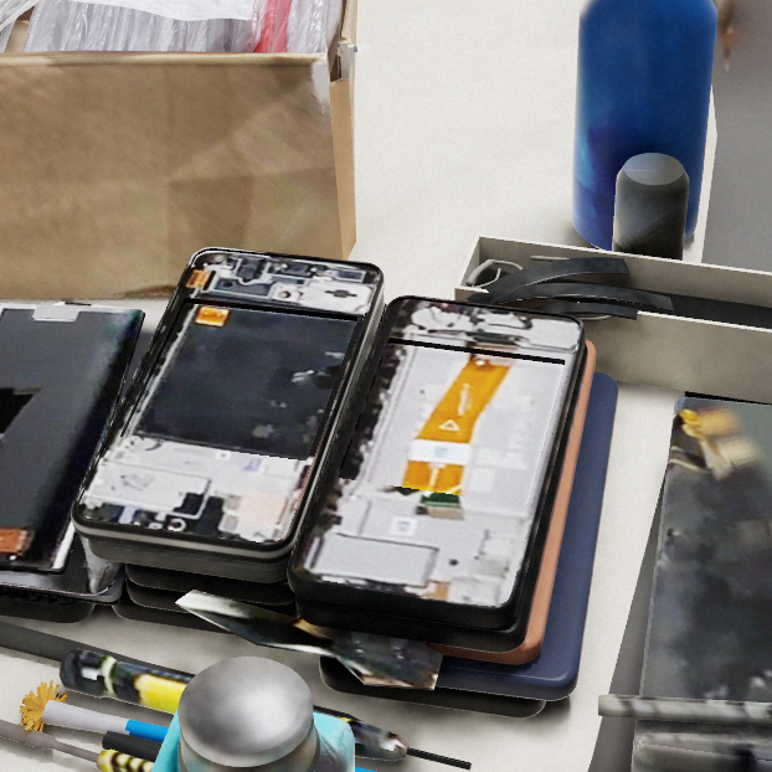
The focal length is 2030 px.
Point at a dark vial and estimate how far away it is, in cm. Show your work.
Position in the image: (646, 210)
Edges: (615, 202), (687, 208)
Size in pixels = sqrt((687 - 615)^2 + (208 - 202)^2) = 72 px
True size: about 2.7 cm
Depth = focal length * true size / size in pixels = 2030 * 2.7 / 72 = 76.1 cm
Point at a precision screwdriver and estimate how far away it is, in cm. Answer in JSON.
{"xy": [81, 674], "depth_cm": 65.0}
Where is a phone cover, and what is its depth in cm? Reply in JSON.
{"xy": [96, 572], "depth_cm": 68.0}
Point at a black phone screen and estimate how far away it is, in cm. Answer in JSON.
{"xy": [16, 462], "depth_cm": 72.2}
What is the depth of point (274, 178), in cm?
80.3
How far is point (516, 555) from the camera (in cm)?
63.5
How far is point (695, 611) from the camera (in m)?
0.631
